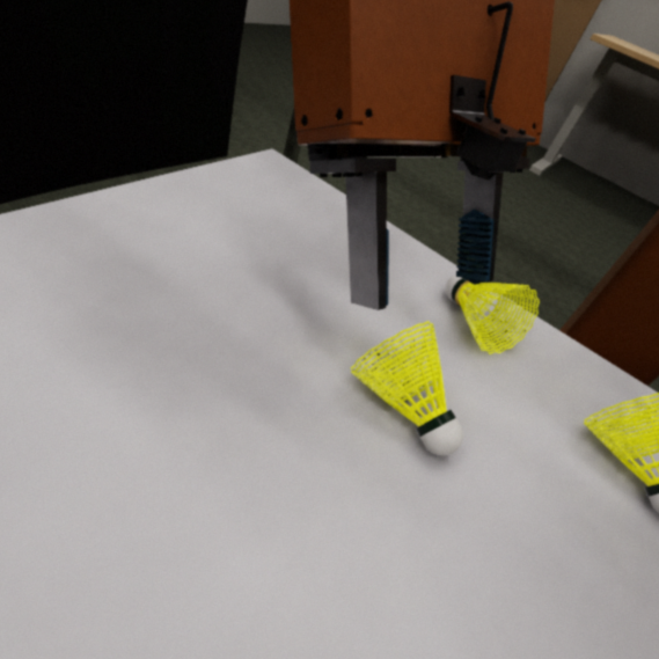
Prompt: For this image, determine the depth of the yellow shuttlecock at 446,434. Give it in centimetres.
Response: 29.4

Prompt: the depth at point 12,66? Give it in centimetres.
Response: 114.6

Prompt: The yellow shuttlecock at 446,434 from point 229,30, distance? Give it in centimetres.
Response: 169.1

Prompt: Which of point 152,42 and point 38,465 is at the greater distance from the camera?
Response: point 152,42

